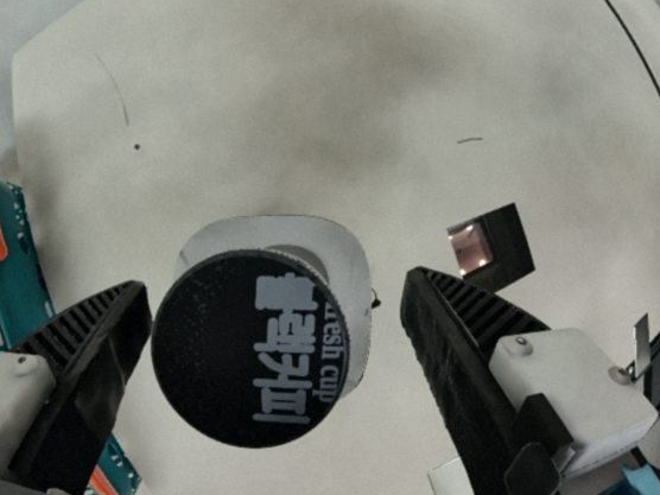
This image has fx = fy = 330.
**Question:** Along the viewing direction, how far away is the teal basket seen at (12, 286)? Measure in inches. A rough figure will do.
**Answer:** About 6in.

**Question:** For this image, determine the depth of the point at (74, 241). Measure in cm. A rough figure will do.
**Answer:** Close to 21cm.

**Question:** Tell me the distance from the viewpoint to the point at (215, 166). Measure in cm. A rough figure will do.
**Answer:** Estimated at 22cm.

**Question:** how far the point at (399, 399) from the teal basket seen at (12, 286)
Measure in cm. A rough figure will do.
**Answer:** Best guess: 30cm.

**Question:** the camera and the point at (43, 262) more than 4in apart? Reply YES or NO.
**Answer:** YES

